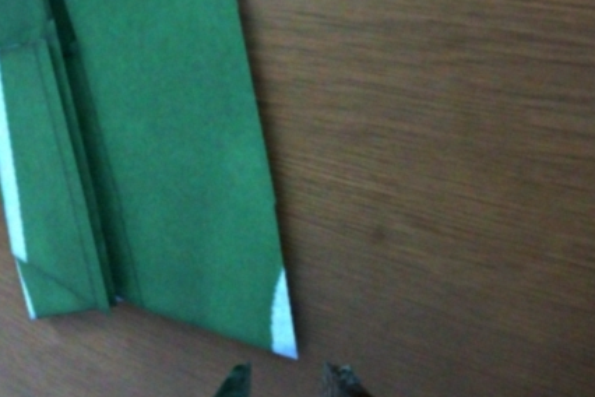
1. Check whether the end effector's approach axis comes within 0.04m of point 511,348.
no
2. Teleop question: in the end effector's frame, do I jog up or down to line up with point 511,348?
down
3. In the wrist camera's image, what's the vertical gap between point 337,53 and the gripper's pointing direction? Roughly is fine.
up by 0.07m
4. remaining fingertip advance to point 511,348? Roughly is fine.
0.05m
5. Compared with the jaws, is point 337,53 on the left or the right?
right
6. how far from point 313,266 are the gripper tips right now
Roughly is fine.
0.09m
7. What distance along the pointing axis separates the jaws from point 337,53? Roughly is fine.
0.09m
